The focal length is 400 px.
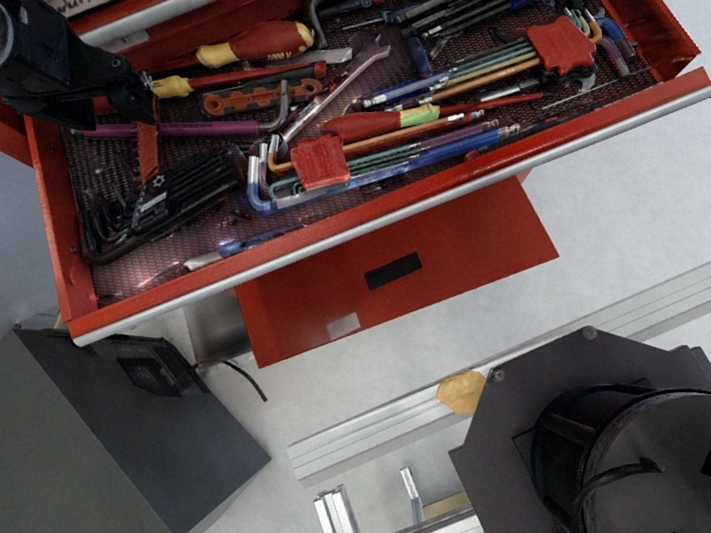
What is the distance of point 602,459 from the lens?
15.6 cm

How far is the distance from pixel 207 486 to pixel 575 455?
733mm

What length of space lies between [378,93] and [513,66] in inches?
4.46

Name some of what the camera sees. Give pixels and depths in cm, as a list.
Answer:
- open tool drawer [393, 206]: 29.1 cm
- orange bit holder [268, 94]: 35.0 cm

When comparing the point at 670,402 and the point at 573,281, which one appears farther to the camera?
the point at 573,281

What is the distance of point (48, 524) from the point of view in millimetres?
597

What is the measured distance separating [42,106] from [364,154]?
8.74 inches

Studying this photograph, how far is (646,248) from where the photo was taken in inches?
42.26

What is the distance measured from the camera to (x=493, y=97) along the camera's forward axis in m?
0.330

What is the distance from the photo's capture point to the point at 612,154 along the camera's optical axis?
114.2 cm

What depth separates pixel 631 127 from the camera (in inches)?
11.41

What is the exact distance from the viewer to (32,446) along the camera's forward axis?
0.626 meters

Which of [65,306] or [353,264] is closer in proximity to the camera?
[65,306]

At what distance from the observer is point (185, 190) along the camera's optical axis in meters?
0.326

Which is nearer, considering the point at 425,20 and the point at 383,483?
the point at 425,20

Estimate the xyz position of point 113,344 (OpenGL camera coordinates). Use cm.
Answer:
(-54.1, -17.5, -89.0)

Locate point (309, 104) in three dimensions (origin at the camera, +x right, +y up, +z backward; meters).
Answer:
(-0.039, 0.139, -0.342)

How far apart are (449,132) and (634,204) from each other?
1.048 meters
